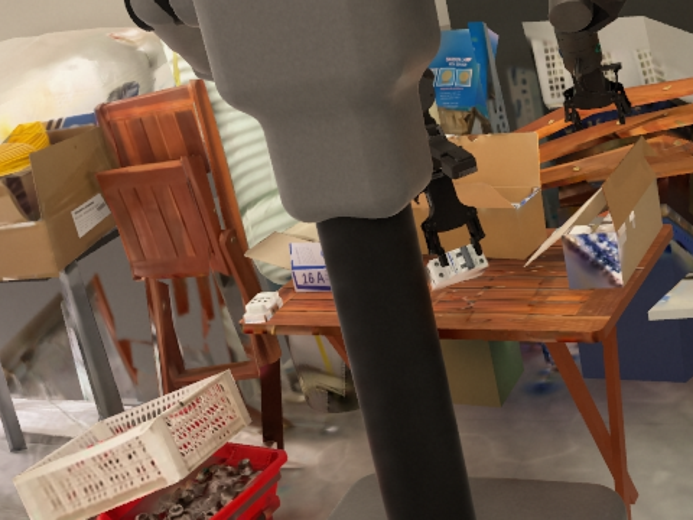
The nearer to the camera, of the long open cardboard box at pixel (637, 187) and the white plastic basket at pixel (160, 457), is the long open cardboard box.
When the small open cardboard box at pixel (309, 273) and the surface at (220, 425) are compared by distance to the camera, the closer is the small open cardboard box at pixel (309, 273).
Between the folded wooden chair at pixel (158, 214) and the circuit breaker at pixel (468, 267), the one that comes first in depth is the circuit breaker.
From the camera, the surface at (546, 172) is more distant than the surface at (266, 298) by 1.0 feet.
